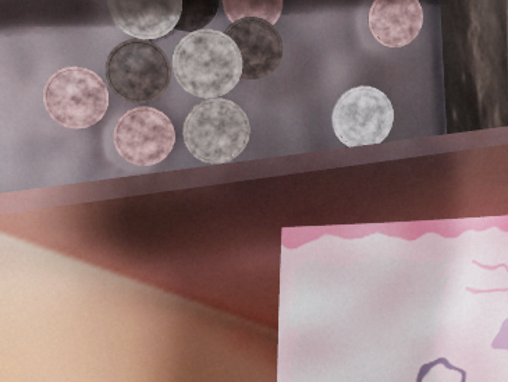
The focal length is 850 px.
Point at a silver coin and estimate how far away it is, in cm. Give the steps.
Location: (212, 75)
Edge pixels: (172, 64), (242, 64)
Apparent size = 242 - 172 = 70 px
Physical size ≈ 2.3 cm
Distance = focal length * physical size / apparent size = 850 * 2.3 / 70 = 27.9 cm
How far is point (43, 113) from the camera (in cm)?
27.6
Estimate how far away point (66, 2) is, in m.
0.27
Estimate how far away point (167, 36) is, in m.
0.28
